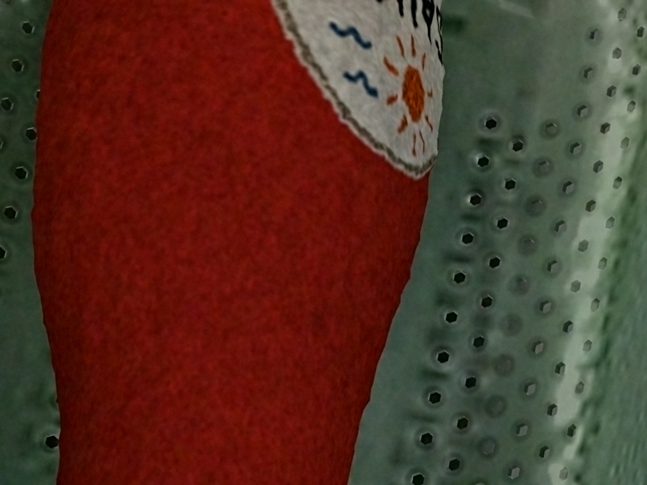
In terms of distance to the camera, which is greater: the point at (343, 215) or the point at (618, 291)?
the point at (618, 291)
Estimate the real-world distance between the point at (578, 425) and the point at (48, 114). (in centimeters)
13 cm
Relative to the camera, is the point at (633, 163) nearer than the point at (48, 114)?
no
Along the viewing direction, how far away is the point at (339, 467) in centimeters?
34 cm
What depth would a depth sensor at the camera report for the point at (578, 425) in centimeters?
42 cm
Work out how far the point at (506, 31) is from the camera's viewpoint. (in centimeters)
46 cm
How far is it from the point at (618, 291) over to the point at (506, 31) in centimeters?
7 cm
